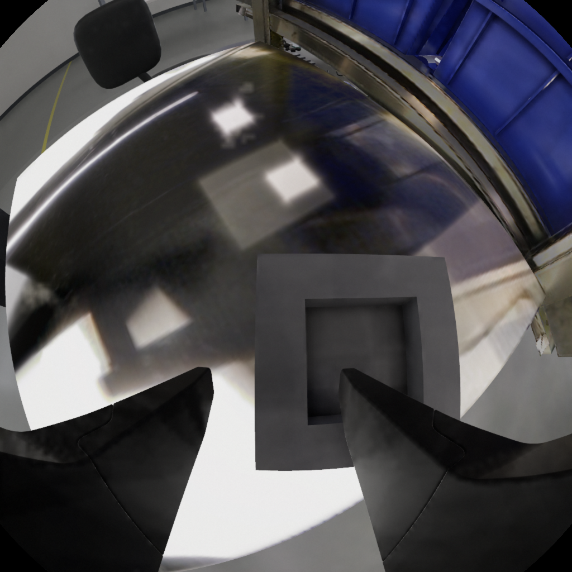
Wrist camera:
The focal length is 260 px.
quick q: the surface at x=279, y=409 under 6 cm from the cam? (Y/N)
=> N.
Let me know the depth of the surface at x=280, y=549.
=> 66.2 cm or so.
how far is it the surface at x=437, y=313 to the surface at x=566, y=277
=> About 27.3 cm, straight-line.
camera to the surface at x=437, y=313 distance pls
=> I'd estimate 10.0 cm.
I want to know how far the surface at x=409, y=277 is from the camera.
=> The surface at x=409, y=277 sits about 10.5 cm away.
